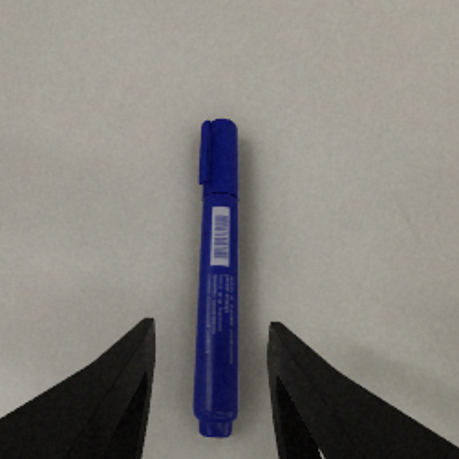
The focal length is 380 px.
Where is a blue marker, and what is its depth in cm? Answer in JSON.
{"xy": [220, 339], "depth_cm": 13.9}
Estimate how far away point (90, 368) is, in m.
0.072
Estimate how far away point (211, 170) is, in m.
0.169
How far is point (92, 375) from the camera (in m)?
0.069
